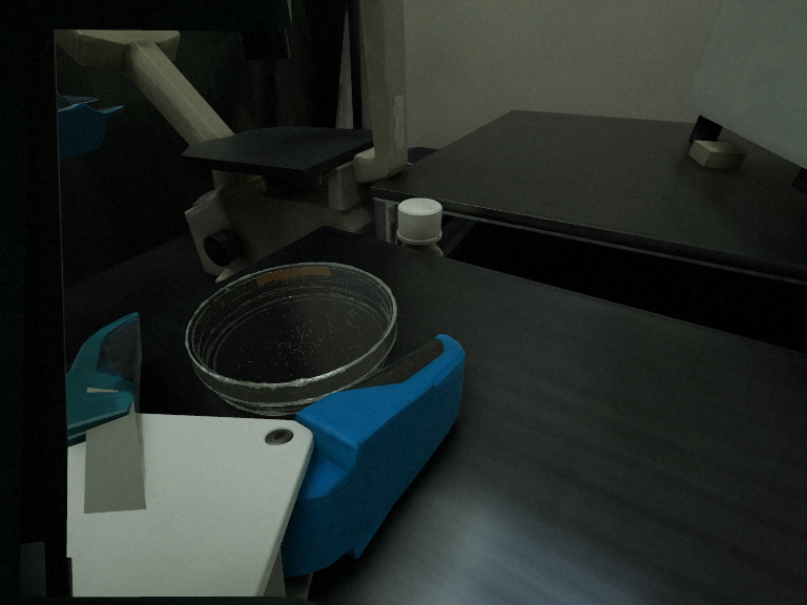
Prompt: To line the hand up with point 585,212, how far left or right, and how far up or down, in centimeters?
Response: Right 18.8cm, up 4.4cm

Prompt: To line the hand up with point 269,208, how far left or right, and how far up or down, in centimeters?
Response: Left 12.5cm, up 3.1cm

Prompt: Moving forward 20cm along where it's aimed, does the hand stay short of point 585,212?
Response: No

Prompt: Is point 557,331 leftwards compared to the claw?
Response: No

